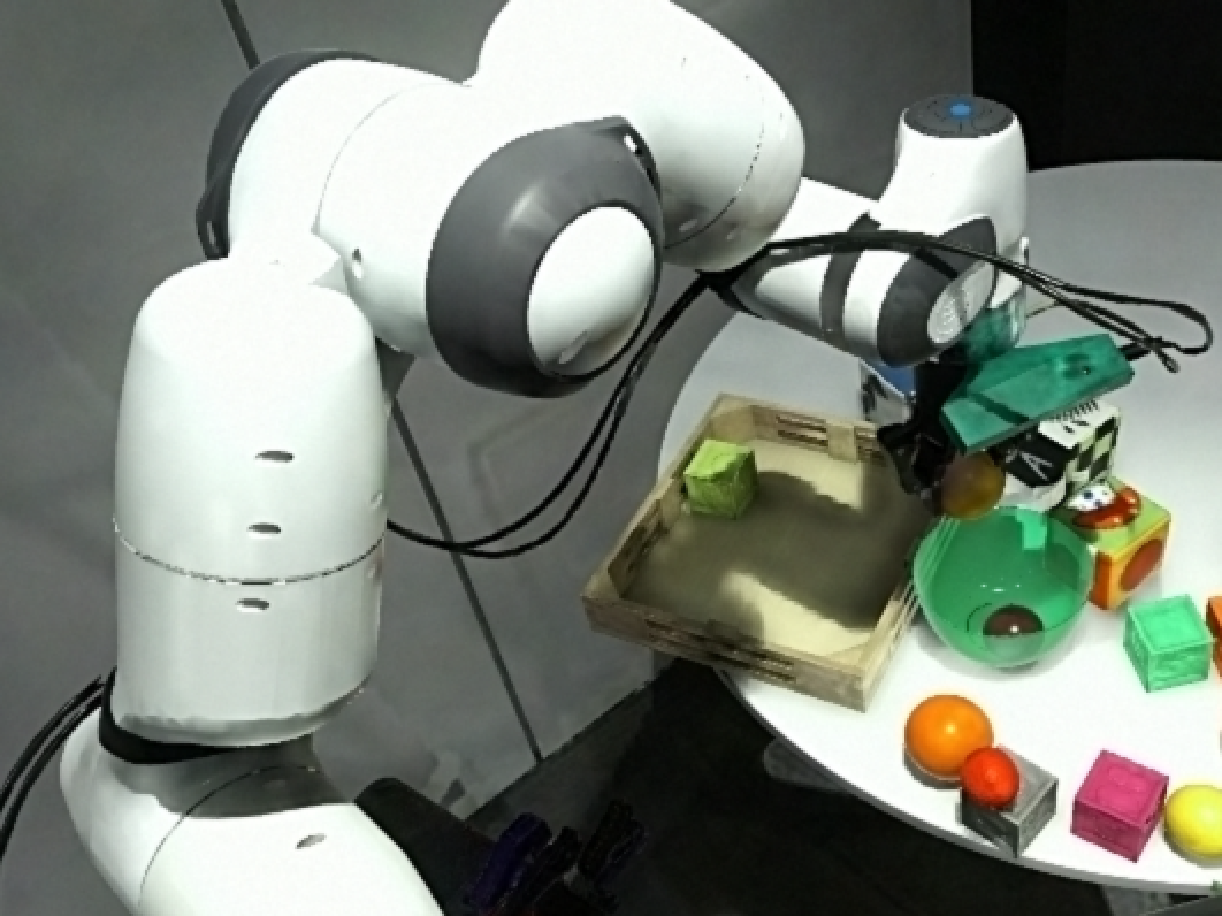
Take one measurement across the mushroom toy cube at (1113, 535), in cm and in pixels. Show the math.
Real span ≈ 10.1 cm
Edges: (1079, 490), (1146, 579)
Span in pixels = √((1146 − 1079)² + (579 − 490)²) = 111 px
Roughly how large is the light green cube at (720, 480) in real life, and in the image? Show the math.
Real span ≈ 7.3 cm
Edges: (713, 515), (729, 444)
Span in pixels = √((729 − 713)² + (515 − 444)²) = 73 px
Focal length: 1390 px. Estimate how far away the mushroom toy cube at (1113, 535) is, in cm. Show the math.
Distance = focal length × real span ÷ span in pixels = 1390 × 10.1 ÷ 111 = 126.5 cm
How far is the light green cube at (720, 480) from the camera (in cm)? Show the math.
Distance = focal length × real span ÷ span in pixels = 1390 × 7.3 ÷ 73 = 139.0 cm
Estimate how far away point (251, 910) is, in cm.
60.0
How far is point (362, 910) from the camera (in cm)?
60.1
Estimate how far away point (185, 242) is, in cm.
135.7
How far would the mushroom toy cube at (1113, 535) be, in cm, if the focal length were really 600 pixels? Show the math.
Distance = focal length × real span ÷ span in pixels = 600 × 10.1 ÷ 111 = 54.6 cm
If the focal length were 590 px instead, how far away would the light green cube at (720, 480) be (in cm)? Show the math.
Distance = focal length × real span ÷ span in pixels = 590 × 7.3 ÷ 73 = 59.0 cm
